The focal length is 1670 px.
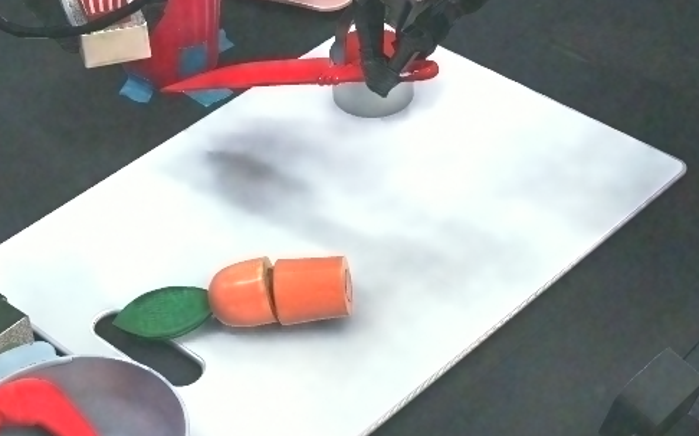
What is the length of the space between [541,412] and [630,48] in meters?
0.351

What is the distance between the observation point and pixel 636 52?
1.145 metres

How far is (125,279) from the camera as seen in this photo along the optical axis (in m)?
0.988

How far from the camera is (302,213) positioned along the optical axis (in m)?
1.023

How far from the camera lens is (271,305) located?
928mm

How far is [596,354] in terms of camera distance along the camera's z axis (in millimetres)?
924

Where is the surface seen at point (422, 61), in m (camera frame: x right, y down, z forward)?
(0.042, -0.090, 0.958)

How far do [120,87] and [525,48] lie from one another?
0.281m

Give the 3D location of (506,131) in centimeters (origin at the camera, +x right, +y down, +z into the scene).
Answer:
(10.2, -5.6, 107.5)

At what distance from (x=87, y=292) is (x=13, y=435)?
0.128 meters

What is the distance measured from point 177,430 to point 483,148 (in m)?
0.307

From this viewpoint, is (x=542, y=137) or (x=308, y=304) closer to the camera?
(x=308, y=304)

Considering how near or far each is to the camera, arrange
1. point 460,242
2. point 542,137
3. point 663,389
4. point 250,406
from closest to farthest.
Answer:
point 663,389 → point 250,406 → point 460,242 → point 542,137

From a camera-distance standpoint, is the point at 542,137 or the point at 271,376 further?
the point at 542,137

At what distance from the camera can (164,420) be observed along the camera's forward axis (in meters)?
0.870

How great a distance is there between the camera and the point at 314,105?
3.640ft

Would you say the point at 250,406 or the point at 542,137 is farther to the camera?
the point at 542,137

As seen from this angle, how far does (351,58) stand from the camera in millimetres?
1125

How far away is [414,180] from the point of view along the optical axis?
1041 millimetres

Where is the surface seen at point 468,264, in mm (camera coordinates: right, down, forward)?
(70, 27, 979)

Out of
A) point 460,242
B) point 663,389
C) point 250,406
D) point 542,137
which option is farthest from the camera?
point 542,137

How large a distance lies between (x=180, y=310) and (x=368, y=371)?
11.4cm

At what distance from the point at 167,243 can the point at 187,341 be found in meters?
0.088
